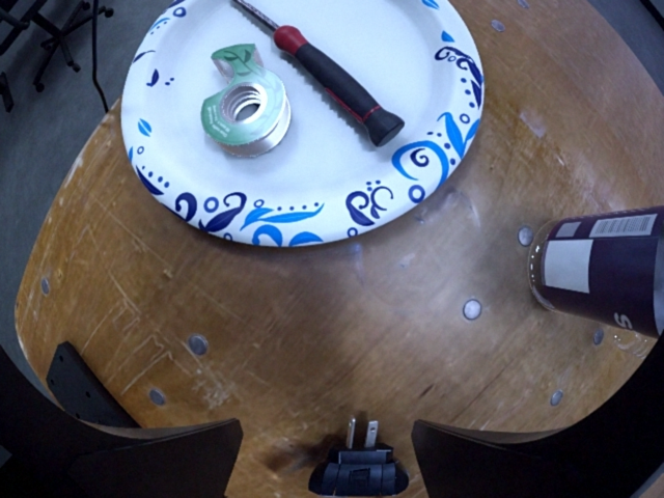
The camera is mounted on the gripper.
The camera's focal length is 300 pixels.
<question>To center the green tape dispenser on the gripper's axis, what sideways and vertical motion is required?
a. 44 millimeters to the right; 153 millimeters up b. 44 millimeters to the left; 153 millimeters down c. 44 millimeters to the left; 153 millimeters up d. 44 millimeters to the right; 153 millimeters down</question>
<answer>c. 44 millimeters to the left; 153 millimeters up</answer>
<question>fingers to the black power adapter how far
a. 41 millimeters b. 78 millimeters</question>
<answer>b. 78 millimeters</answer>
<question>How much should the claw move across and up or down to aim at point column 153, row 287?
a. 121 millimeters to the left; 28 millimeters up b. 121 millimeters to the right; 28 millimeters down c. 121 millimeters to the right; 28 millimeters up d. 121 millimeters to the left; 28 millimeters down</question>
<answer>a. 121 millimeters to the left; 28 millimeters up</answer>
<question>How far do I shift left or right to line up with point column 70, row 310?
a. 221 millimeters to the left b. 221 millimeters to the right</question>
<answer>a. 221 millimeters to the left</answer>
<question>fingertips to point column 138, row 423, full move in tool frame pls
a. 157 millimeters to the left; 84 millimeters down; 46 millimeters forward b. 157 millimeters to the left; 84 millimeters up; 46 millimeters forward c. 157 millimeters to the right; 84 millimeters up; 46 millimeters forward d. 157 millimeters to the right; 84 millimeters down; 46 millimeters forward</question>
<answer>a. 157 millimeters to the left; 84 millimeters down; 46 millimeters forward</answer>
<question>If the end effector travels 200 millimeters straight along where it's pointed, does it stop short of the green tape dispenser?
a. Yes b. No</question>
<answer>b. No</answer>
